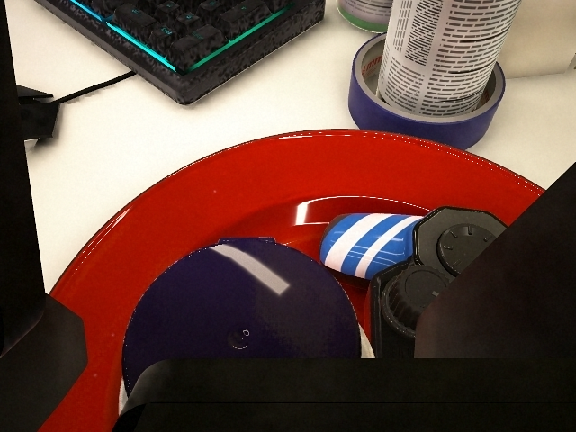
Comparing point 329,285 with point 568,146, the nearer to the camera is point 329,285.
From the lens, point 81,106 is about 11.7 inches away.
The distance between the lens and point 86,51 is 13.0 inches.
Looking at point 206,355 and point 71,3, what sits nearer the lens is point 206,355.
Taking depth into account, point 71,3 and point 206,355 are 12.8 inches apart.
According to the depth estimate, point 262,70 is 12.5 inches from the camera.
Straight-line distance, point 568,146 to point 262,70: 7.5 inches.
